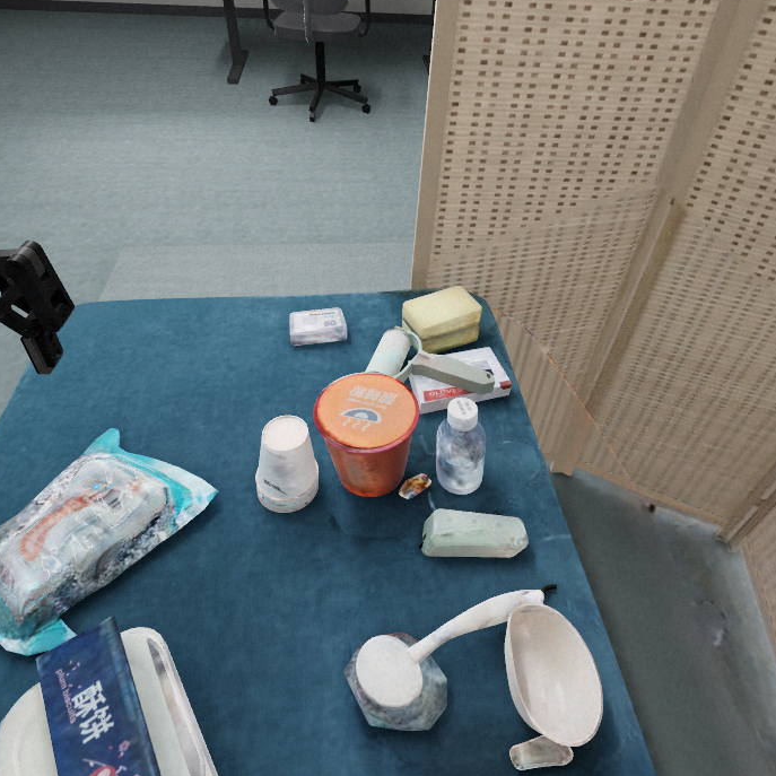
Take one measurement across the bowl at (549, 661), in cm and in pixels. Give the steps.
Real span ~ 8.4 cm
Opposite edges: (508, 681), (599, 676)
Span in the image = sqrt((599 - 508)**2 + (681 - 676)**2) = 91 px
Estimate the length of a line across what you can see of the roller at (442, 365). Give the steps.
Real span ~ 18.0 cm
Opposite edges: (376, 347), (494, 380)
Span in the image = sqrt((494 - 376)**2 + (380 - 347)**2) = 123 px
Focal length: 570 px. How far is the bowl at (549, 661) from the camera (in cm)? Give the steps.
Depth = focal length * real span / span in the image = 570 * 8.4 / 91 = 52.6 cm
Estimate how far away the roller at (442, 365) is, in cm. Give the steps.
Depth = focal length * real span / span in the image = 570 * 18.0 / 123 = 83.4 cm
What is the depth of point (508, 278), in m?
1.17
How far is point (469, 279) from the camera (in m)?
1.16
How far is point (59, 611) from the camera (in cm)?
56.6
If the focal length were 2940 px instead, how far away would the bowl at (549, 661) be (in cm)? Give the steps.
Depth = focal length * real span / span in the image = 2940 * 8.4 / 91 = 271.4 cm
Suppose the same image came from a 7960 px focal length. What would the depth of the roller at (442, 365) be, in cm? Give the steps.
Depth = focal length * real span / span in the image = 7960 * 18.0 / 123 = 1164.9 cm
